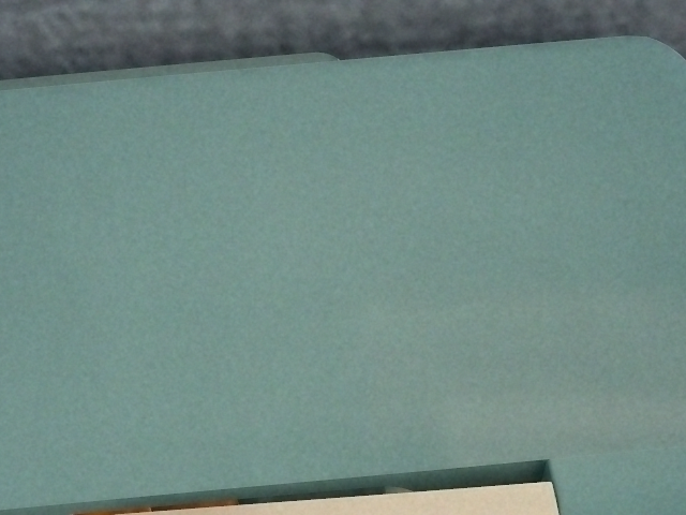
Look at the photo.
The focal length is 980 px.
[request] How far from the camera would you say the spot at (269, 204) is in millimetres? Return JSON.
[reply] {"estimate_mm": 157}
[request] please estimate depth for the spot at (44, 350)
(in millimetres) Return JSON.
[reply] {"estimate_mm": 140}
[request] What's the camera's distance to the spot at (580, 358) in millimetres? Return JSON.
[reply] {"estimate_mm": 133}
[request] So how far is the spot at (591, 396) from the spot at (461, 261) in millimetres? Return JSON.
[reply] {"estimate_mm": 29}
[request] From this vantage point, how far off is the spot at (259, 34) in millimetres? Return JSON.
[reply] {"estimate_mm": 196}
[request] What's the z-distance of the spot at (591, 396) from the camera in millimetres? Return JSON.
[reply] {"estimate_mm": 129}
[request] What depth does the camera see the spot at (461, 261) at in millimetres? Return JSON.
[reply] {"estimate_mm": 146}
